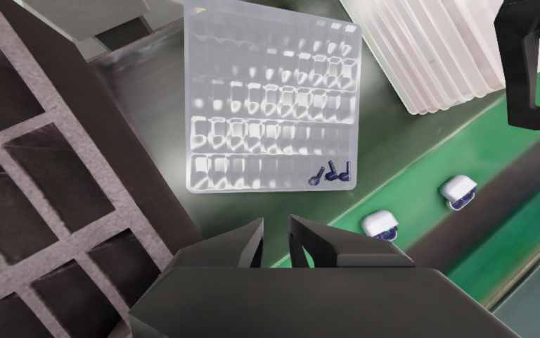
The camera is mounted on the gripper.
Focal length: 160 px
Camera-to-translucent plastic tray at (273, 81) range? about 24.5 cm
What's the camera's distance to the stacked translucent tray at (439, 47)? about 21.5 cm
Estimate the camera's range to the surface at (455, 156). about 33.2 cm
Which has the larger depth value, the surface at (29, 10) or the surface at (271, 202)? the surface at (29, 10)
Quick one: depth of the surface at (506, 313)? about 38.6 cm
